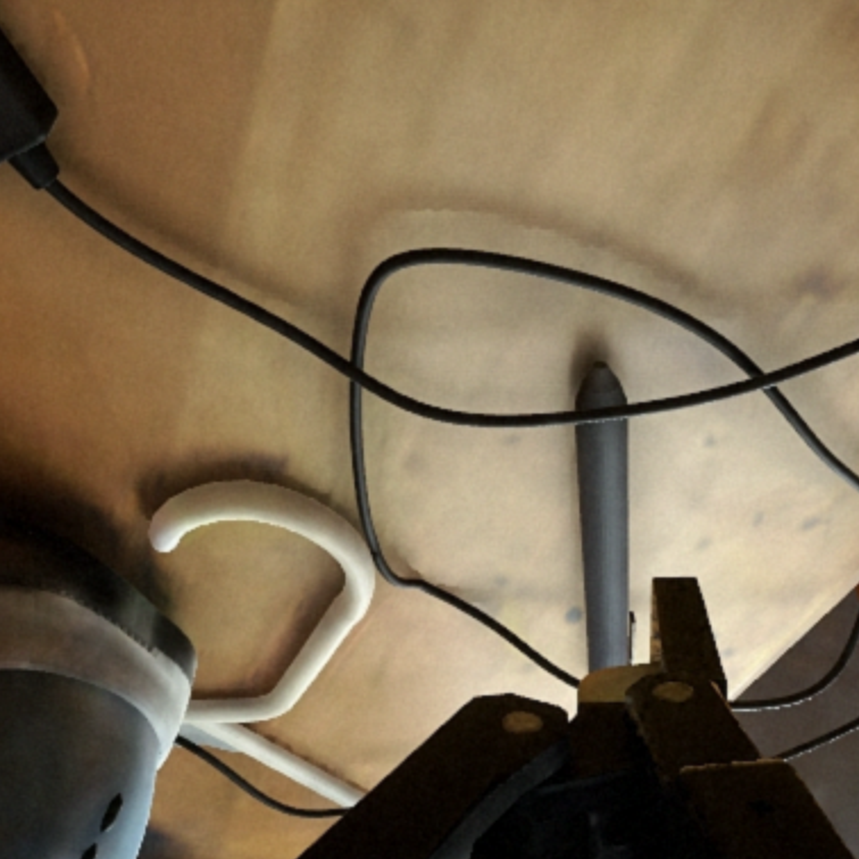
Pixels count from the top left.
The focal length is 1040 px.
the dark pen @ [601, 510] lateral side vs the fingertips ... Left
lens-to-white hanger @ [314, 519] distance ... 24 cm
claw alignment to the black usb cable @ [17, 135] ... 12 cm to the left, 7 cm up
remaining stroke from the jaw tips to the dark pen @ [601, 510] ... 8 cm
the white hanger @ [314, 519] horizontal side vs hand ... Left
end effector centering move for the surface at [501, 264] ... 5 cm to the left, 5 cm up
